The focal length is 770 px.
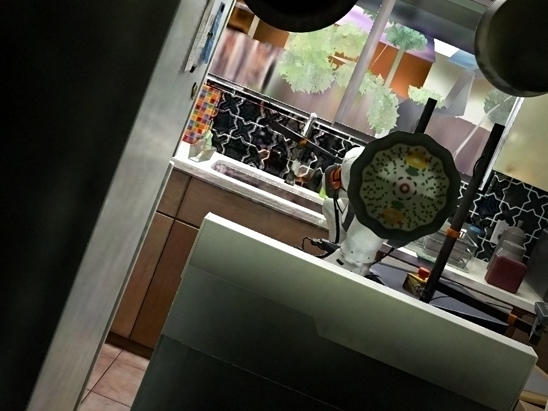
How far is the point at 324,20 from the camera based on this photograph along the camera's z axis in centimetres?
149.9

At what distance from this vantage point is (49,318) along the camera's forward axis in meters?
1.690

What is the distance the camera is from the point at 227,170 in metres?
3.819

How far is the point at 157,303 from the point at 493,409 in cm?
205.5

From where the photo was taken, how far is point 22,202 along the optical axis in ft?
5.412

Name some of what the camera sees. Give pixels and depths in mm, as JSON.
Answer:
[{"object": "white paper note", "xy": [192, 55], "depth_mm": 1888}, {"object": "dark red container", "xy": [504, 268], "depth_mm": 3331}, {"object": "blue note", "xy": [214, 30], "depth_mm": 2076}, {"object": "decorative plate", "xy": [403, 205], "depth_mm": 1518}]

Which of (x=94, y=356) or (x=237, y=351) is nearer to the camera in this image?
(x=237, y=351)

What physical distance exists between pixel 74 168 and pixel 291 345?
598mm

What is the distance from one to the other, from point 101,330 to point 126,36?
109.8 cm

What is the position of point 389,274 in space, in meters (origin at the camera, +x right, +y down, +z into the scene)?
(0.420, 0.249, 2.778)

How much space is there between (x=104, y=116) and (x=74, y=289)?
393 mm

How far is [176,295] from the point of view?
164.0 centimetres

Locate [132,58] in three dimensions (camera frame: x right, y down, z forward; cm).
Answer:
(-29.1, -30.3, 158.1)

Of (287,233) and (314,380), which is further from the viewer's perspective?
(287,233)

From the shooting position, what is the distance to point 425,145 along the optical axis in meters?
1.507

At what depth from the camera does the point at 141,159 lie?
1843mm

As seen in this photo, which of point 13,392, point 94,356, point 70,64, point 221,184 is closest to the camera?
point 70,64

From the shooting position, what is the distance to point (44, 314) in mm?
1689
